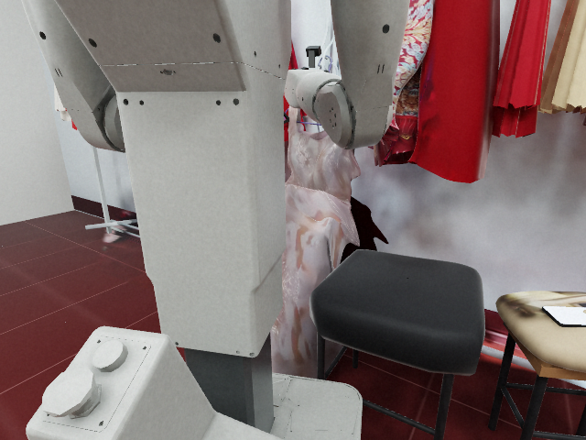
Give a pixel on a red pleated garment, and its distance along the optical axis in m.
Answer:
(526, 44), 0.691 m

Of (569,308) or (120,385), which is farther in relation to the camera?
(569,308)

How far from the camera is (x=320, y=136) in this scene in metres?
1.171

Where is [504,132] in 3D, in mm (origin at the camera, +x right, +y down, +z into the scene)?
(517, -213, 759)

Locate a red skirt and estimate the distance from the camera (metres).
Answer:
(446,129), 0.799 metres

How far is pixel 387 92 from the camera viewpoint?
0.491 meters

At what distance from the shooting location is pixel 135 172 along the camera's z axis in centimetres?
46.0

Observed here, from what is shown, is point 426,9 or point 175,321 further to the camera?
point 426,9

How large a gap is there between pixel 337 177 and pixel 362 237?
0.294 metres

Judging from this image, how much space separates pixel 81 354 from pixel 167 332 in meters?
0.197

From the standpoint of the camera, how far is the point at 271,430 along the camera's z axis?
69.7cm

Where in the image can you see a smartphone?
(567, 320)

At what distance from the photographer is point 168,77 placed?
39.6cm

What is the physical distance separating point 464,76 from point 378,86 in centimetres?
46.4

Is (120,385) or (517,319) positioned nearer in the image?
(120,385)

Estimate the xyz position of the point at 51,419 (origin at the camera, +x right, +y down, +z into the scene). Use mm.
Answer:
(-210, 175, 300)

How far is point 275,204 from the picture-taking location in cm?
51.8

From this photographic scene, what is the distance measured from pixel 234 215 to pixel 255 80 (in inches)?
6.87

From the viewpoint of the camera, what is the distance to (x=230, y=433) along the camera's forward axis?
459 millimetres

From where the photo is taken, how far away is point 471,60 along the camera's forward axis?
791mm
